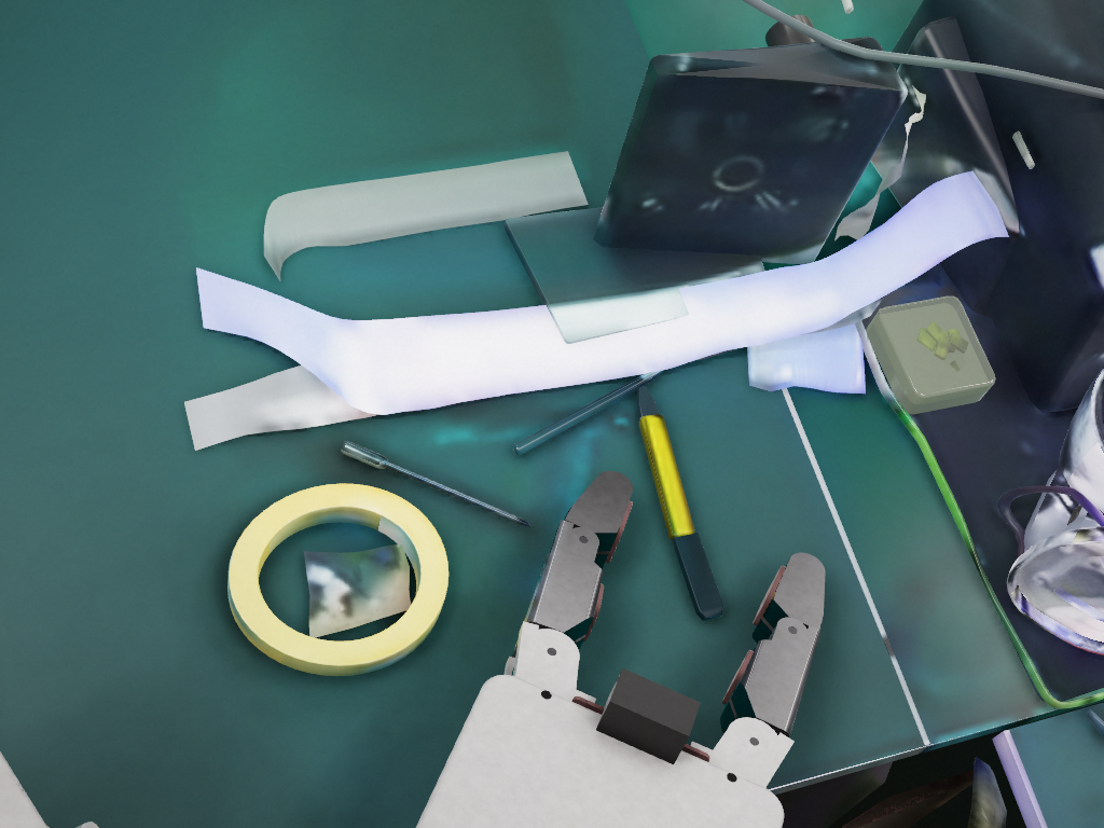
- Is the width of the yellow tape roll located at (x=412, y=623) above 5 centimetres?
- yes
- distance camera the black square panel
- roughly 95.5 centimetres
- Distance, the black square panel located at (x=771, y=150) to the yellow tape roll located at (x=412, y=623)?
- roughly 33.2 centimetres
